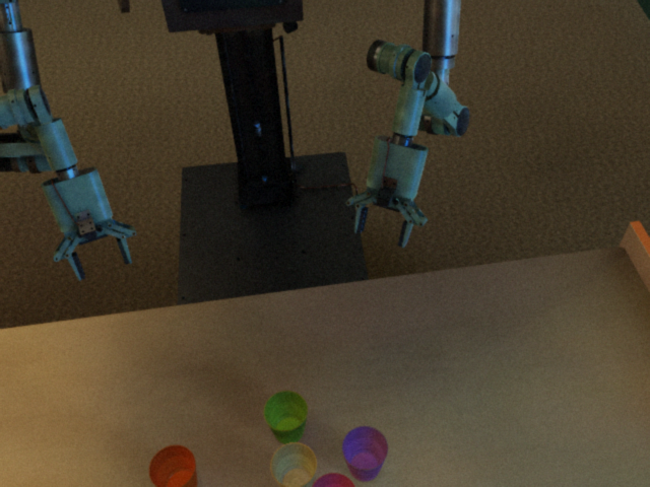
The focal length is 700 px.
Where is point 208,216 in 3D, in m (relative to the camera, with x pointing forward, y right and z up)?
(2.111, -0.351, 0.081)

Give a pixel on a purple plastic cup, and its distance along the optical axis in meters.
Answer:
(370,456), 1.243 meters

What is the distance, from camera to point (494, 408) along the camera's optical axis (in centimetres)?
129.5

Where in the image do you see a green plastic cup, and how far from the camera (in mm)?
(282, 413), 1282 mm

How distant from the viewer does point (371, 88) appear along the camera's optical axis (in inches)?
120.25

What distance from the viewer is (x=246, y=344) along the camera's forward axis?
4.589 ft

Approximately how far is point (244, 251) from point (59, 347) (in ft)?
2.33

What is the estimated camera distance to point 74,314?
2.35 meters

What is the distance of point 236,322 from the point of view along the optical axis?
143.3cm

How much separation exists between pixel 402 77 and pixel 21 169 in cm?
82.0

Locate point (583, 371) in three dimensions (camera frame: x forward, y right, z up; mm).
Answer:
(1336, 494, -245)

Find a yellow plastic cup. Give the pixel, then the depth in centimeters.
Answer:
[291, 470], 123.1 centimeters

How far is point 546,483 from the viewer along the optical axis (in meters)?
1.20

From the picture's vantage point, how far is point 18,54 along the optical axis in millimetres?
1362

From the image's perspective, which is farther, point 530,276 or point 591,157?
point 591,157

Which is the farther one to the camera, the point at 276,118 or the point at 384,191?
the point at 276,118

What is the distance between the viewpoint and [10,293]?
241.6cm

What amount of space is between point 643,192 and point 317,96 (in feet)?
4.48

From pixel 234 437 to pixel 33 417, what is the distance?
385 millimetres

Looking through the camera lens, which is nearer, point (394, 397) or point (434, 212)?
point (394, 397)
